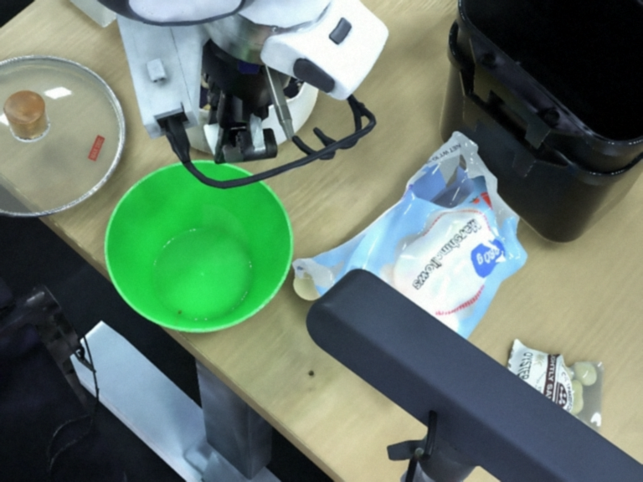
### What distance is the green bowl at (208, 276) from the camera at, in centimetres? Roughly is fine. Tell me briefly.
Estimated at 110 cm.

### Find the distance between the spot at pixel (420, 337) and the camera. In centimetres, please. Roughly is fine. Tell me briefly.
Roughly 56 cm.

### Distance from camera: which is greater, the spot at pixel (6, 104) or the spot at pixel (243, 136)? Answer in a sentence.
The spot at pixel (6, 104) is more distant.

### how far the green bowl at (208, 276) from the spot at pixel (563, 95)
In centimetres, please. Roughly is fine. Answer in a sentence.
They're about 36 cm apart.

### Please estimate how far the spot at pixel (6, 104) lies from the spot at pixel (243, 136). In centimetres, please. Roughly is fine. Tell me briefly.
28 cm

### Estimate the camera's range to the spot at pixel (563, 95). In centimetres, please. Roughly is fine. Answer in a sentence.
The depth is 113 cm.

